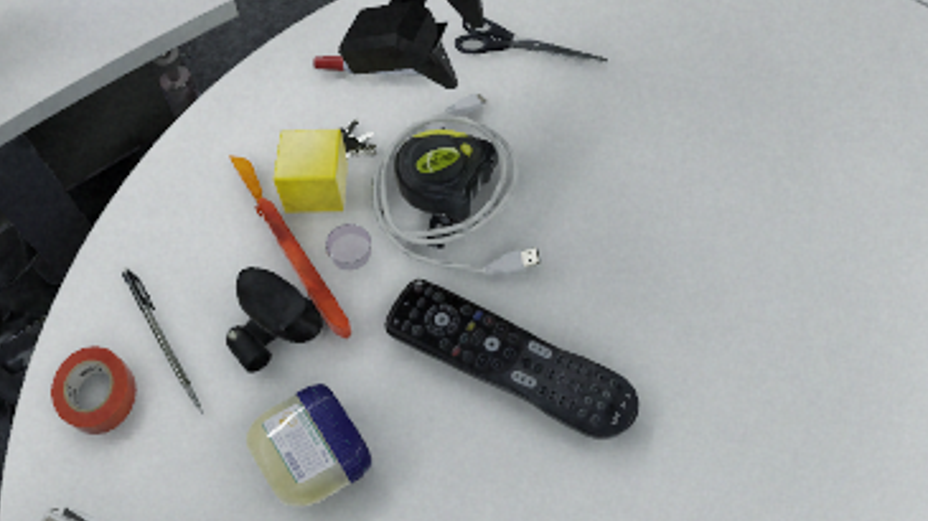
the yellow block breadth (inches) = 2.4
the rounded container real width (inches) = 2.7
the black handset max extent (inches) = 7.5
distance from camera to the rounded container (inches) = 18.5
